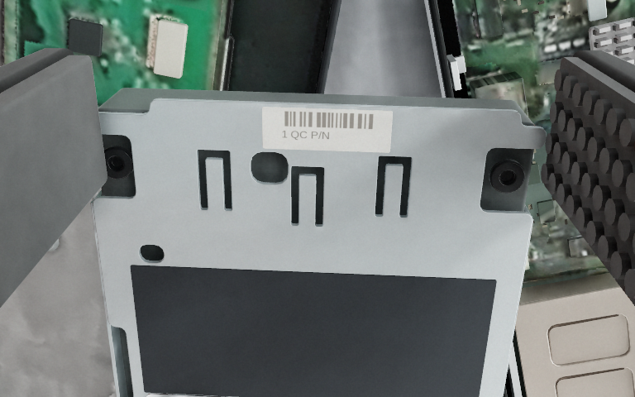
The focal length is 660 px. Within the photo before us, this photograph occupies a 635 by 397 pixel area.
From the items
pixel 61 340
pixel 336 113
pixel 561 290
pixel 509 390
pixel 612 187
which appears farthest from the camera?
pixel 509 390

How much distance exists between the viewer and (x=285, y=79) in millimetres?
161

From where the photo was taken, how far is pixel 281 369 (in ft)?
0.399

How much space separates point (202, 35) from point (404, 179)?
68 millimetres

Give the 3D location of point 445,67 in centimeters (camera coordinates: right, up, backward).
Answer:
(3.6, 3.7, -18.8)

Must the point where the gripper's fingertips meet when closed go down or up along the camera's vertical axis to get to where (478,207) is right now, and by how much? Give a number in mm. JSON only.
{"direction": "down", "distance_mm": 17}

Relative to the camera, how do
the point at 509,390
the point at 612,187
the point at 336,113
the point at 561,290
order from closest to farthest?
the point at 612,187, the point at 336,113, the point at 561,290, the point at 509,390

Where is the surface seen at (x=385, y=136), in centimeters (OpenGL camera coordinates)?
(1.0, 0.9, -10.2)

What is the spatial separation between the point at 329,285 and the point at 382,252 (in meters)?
0.011

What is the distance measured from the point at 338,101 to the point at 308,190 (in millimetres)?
17

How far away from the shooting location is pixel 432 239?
0.109 m

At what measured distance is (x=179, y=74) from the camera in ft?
0.501

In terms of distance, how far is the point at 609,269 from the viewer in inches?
3.13

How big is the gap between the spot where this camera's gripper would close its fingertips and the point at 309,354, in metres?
0.045

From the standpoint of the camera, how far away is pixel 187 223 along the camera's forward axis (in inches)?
4.34

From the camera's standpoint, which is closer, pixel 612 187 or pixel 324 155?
pixel 612 187

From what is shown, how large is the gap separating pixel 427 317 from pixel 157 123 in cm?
5.6

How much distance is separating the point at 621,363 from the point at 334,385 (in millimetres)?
141

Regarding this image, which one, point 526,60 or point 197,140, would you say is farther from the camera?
point 526,60

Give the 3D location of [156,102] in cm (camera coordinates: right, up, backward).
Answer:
(-2.5, 1.5, -10.2)

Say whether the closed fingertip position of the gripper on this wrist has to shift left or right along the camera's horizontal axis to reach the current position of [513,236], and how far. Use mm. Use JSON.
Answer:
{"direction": "right", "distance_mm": 31}

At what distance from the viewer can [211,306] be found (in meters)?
0.117

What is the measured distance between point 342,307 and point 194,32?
0.243ft

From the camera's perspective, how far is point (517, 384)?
0.228m

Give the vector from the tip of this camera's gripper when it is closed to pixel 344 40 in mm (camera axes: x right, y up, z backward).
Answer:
(8, 33, -97)

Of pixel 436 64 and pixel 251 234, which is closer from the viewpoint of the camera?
pixel 251 234

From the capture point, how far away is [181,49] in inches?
5.92
